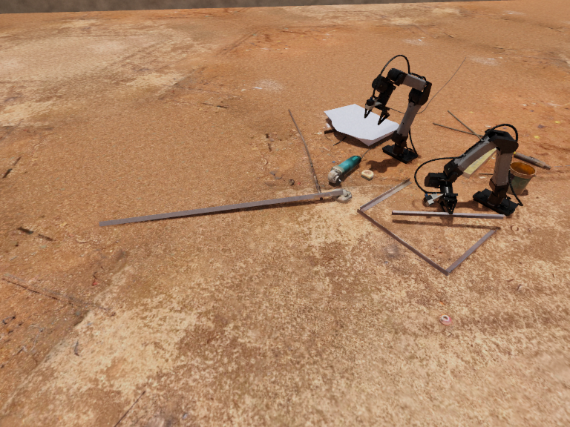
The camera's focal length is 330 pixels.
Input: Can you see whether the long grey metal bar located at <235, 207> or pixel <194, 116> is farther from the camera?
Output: pixel <194, 116>
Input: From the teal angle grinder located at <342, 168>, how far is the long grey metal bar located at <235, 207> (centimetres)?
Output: ~65 centimetres
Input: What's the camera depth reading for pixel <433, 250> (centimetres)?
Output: ~154 centimetres
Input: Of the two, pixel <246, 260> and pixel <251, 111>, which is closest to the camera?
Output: pixel <246, 260>
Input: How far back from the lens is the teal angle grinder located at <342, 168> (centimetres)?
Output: ~190 centimetres
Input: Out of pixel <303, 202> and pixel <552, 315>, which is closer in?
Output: pixel <552, 315>
